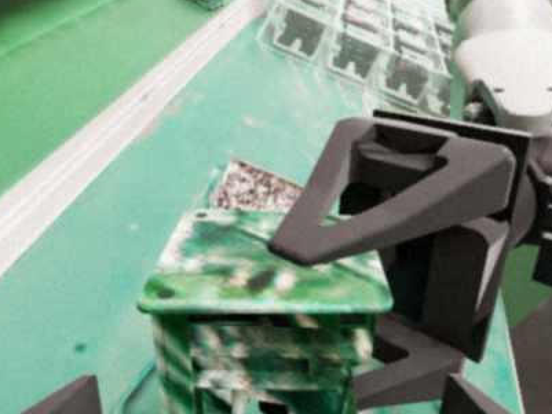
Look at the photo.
**Please report the distance between the lens and the green boxy component at (247, 328).**
121 mm

**From where this photo was taken, how far away is point (549, 184)?**
218 mm

**need distance point (295, 315) to the green boxy component at (247, 328)**
16 mm

**How far is point (295, 315) from me, looking through this camera?**
112 mm

**Does point (285, 198) sit beyond the 200 mm mark from the camera?**
Yes

**Okay, point (260, 398) versus point (383, 373): which one's closer to the camera?**
Point (260, 398)

**Let me check the distance from point (260, 398) to point (549, 184).**
174 mm

